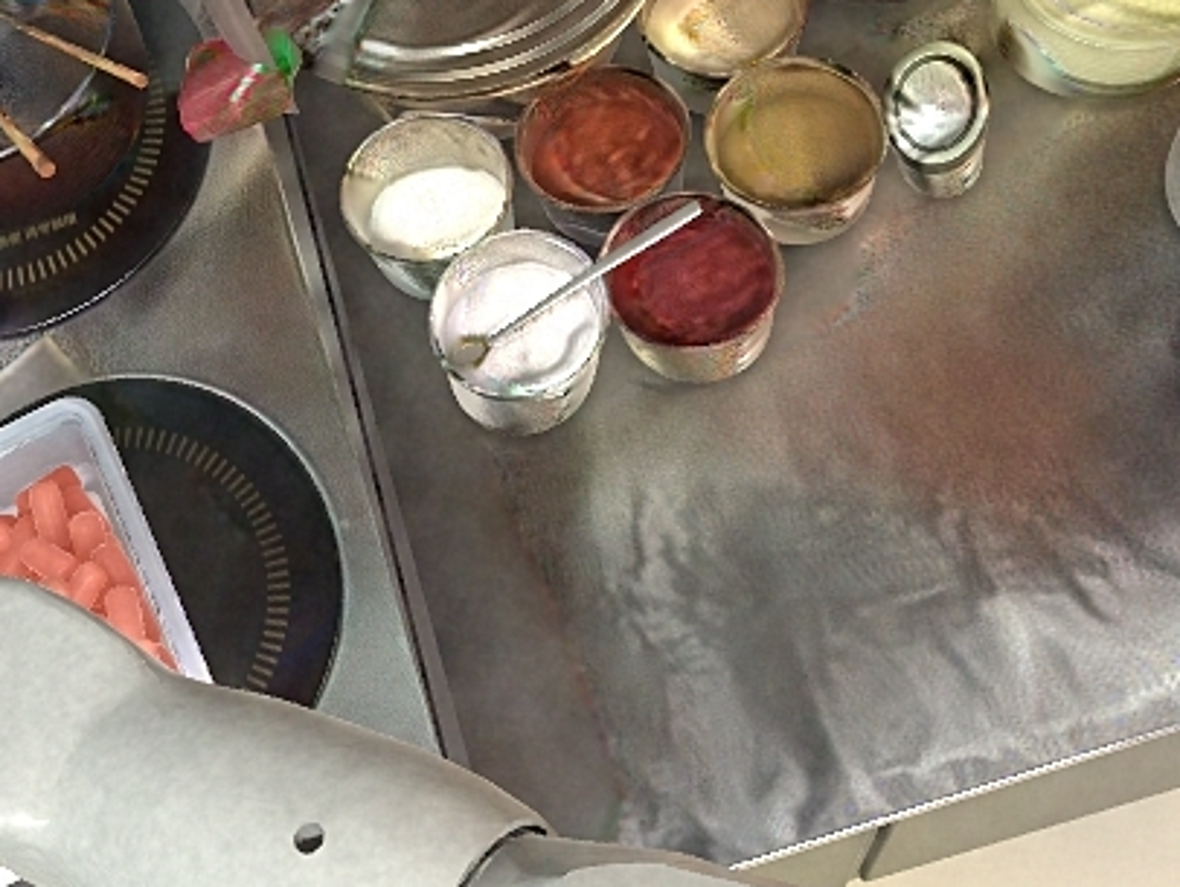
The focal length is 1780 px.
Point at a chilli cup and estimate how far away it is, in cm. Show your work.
Position in the image: (588, 132)
Edges: (534, 194), (679, 97)
Apparent span = √((679 - 534)² + (194 - 97)²) = 174 px
Physical span ≈ 11.7 cm
Depth = focal length × physical span / apparent span = 1780 × 11.7 / 174 = 119.7 cm
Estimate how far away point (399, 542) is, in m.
1.117
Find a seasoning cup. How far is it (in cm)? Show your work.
Position in the image: (803, 170)
Edges: (732, 76), (865, 209)
Apparent span = √((865 - 732)² + (209 - 76)²) = 188 px
Physical span ≈ 12.6 cm
Depth = focal length × physical span / apparent span = 1780 × 12.6 / 188 = 119.3 cm
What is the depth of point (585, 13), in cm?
115.4
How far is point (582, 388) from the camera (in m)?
1.172
